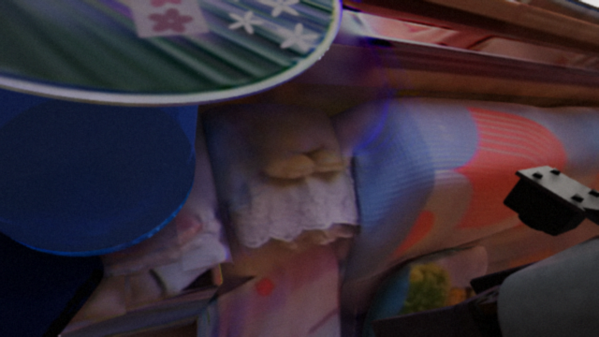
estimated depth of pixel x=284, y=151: 18.5 inches
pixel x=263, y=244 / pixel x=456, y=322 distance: 13.3 inches
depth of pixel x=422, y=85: 22.5 inches
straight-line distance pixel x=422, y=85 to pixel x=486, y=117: 7.4 inches
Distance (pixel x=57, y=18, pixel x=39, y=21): 0.2 inches
